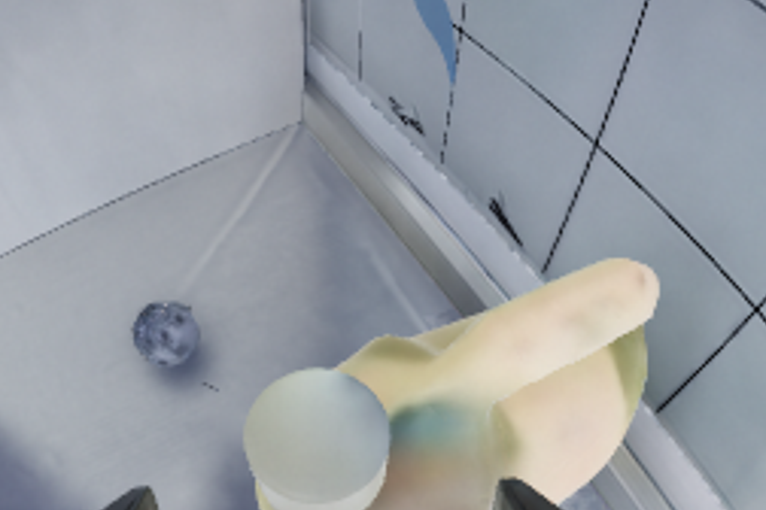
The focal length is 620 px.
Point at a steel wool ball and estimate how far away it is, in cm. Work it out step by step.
Location: (159, 320)
Endpoints: (158, 300), (173, 364)
Apparent size = √((173 − 158)² + (364 − 300)²) = 66 px
Physical size ≈ 4.2 cm
Depth = focal length × physical size ÷ apparent size = 620 × 4.2 ÷ 66 = 39.5 cm
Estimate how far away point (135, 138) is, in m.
0.457
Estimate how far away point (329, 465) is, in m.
0.145
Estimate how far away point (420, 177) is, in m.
0.407
